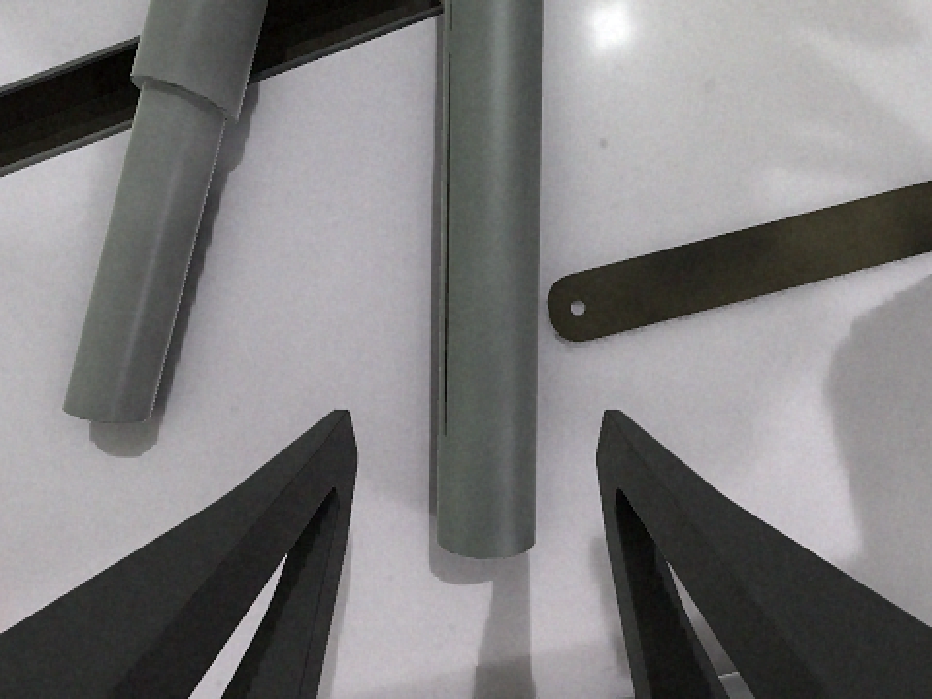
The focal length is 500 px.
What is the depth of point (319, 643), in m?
0.08
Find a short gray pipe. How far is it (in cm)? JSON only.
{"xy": [123, 340], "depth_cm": 13.5}
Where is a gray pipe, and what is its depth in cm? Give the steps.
Pixel: (468, 420)
Opposite edges: (440, 278), (539, 280)
Span in pixels = √((539 − 440)² + (280 − 278)²) = 99 px
Physical span ≈ 2.6 cm
Distance = focal length × physical span ÷ span in pixels = 500 × 2.6 ÷ 99 = 13.1 cm
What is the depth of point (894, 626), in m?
0.04
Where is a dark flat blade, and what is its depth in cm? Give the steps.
Pixel: (715, 266)
Opposite edges: (821, 209), (838, 275)
Span in pixels = √((838 − 821)² + (275 − 209)²) = 68 px
Physical span ≈ 2.1 cm
Distance = focal length × physical span ÷ span in pixels = 500 × 2.1 ÷ 68 = 15.4 cm
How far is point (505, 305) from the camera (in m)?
0.13
